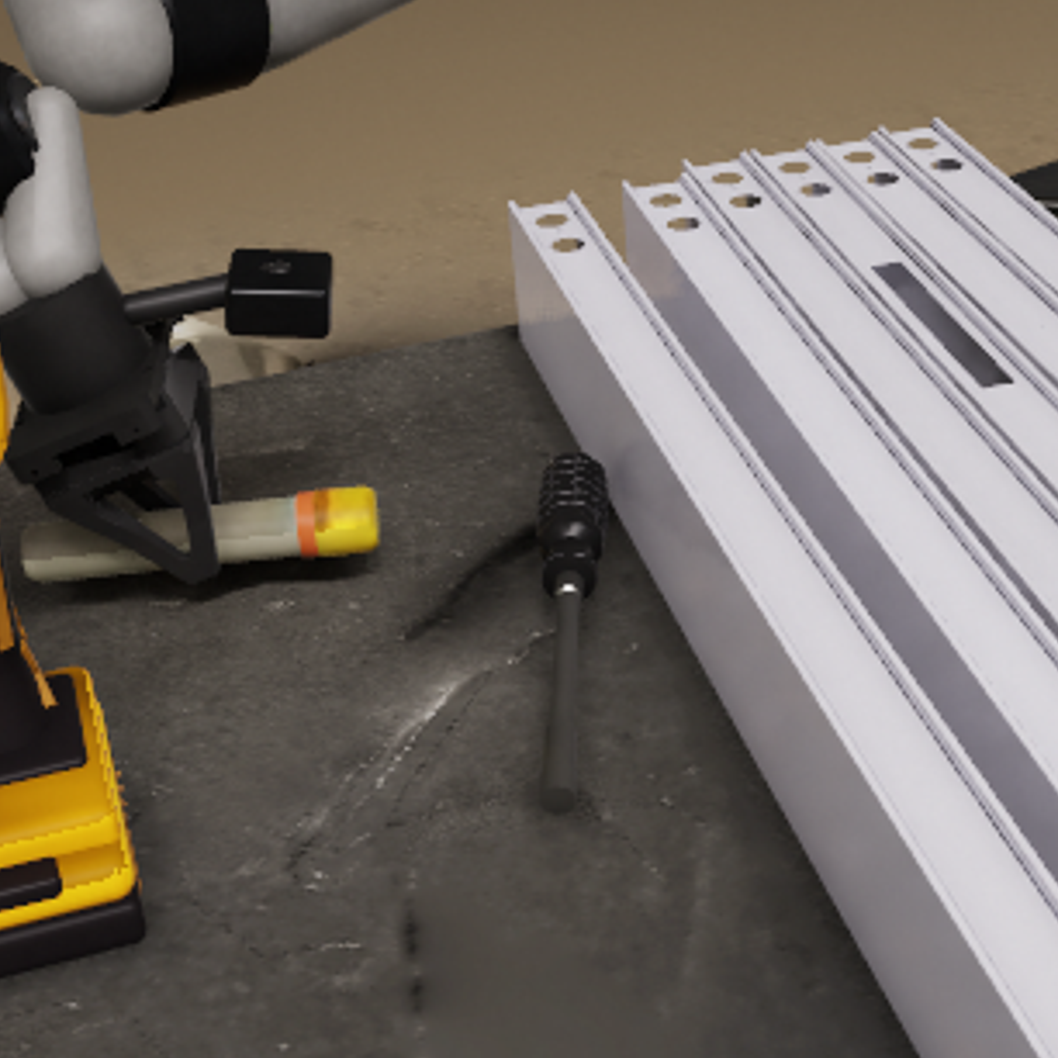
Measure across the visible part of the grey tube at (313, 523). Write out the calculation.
Real size ≈ 6.9 cm
Edge pixels: (215, 536), (376, 516)
Size in pixels = √((376 − 215)² + (536 − 516)²) = 162 px
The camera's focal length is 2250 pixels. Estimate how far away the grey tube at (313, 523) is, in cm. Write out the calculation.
Depth = focal length × real size / size in pixels = 2250 × 6.9 / 162 = 95.8 cm
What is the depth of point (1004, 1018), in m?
0.643
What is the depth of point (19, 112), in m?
0.889
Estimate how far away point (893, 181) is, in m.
1.216
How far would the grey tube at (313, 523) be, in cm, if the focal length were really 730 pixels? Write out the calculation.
Depth = focal length × real size / size in pixels = 730 × 6.9 / 162 = 31.1 cm
